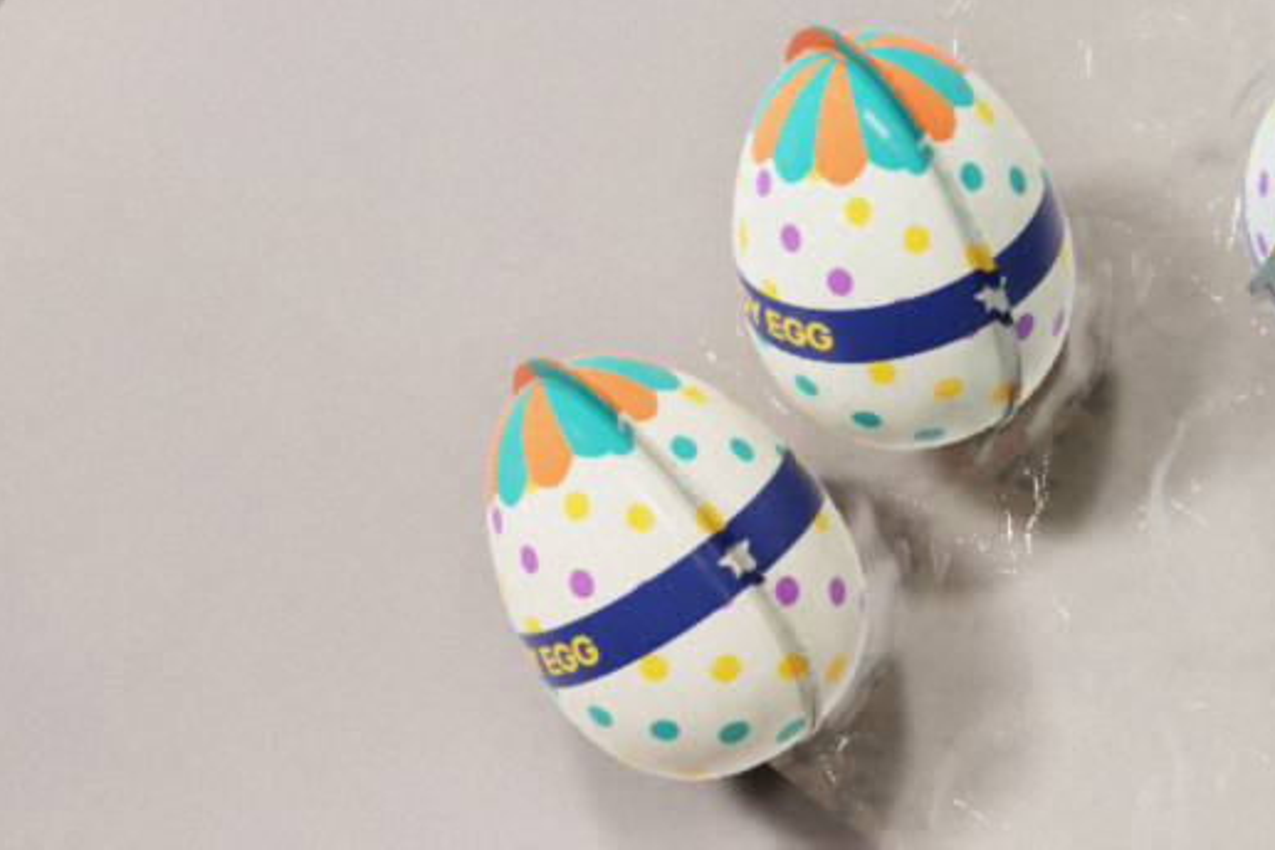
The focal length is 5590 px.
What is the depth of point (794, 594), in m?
0.804
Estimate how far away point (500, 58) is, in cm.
88.9
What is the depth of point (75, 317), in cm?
89.2
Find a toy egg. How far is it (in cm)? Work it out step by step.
Position in the image: (910, 233)
Opposite edges: (904, 34), (904, 449)
Size in pixels = 449 − 34 = 415 px
Physical size ≈ 6.2 cm
Distance from the camera = focal length × physical size / size in pixels = 5590 × 6.2 / 415 = 83.5 cm
